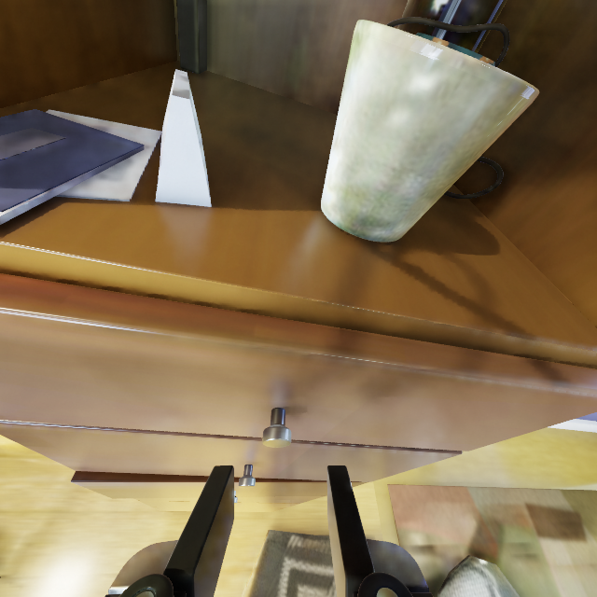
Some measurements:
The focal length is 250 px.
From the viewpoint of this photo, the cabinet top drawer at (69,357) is 97 millimetres away.
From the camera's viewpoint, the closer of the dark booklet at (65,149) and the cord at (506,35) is the dark booklet.
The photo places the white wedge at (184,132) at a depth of 99 millimetres.
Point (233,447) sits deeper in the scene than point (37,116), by 71 millimetres.
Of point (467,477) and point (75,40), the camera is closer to point (75,40).
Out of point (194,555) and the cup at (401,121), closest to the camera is point (194,555).
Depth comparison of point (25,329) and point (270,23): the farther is point (270,23).
